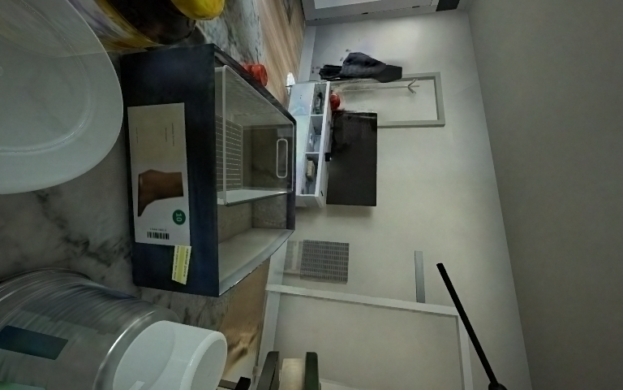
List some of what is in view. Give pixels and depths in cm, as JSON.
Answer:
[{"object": "clear plastic bin", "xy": [240, 132], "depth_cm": 48.3}]

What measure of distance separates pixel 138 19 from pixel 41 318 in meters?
0.201

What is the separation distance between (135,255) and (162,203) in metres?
0.078

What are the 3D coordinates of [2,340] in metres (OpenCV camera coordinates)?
(-0.191, 0.090, 0.135)

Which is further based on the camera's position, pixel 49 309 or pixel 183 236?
pixel 183 236

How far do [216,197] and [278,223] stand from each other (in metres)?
0.322

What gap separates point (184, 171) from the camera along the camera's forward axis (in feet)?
0.763

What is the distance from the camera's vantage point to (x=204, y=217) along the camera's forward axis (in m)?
0.234

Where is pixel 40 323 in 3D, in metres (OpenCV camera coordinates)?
(-0.175, 0.083, 0.140)

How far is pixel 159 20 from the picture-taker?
141mm

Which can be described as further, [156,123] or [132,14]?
[156,123]

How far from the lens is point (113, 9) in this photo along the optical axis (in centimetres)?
12.9

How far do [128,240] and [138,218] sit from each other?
0.106 feet

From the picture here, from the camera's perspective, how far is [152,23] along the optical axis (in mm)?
139

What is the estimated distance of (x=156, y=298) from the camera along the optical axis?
0.973 feet

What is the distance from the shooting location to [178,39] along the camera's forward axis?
161mm

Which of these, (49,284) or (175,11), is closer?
(175,11)

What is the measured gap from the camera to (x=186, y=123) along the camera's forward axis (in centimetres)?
22.8
